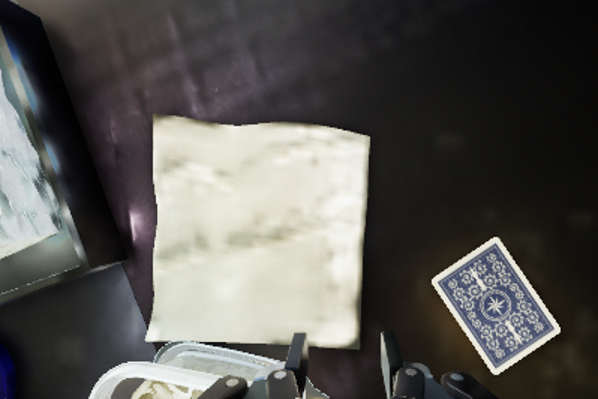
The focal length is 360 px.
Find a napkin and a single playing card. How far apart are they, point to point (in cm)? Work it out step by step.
Napkin: at (290, 227), depth: about 28.6 cm
Single playing card: at (507, 324), depth: about 28.0 cm
Offset in the image plane: about 18.5 cm
Depth offset = 28.6 - 28.0 = 0.6 cm
Total distance = sqrt(offset in the image plane^2 + depth offset^2) = sqrt(18.5^2 + 0.6^2) = 18.5 cm
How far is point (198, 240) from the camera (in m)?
0.29
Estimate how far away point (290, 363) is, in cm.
16.2
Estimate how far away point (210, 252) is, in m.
0.29
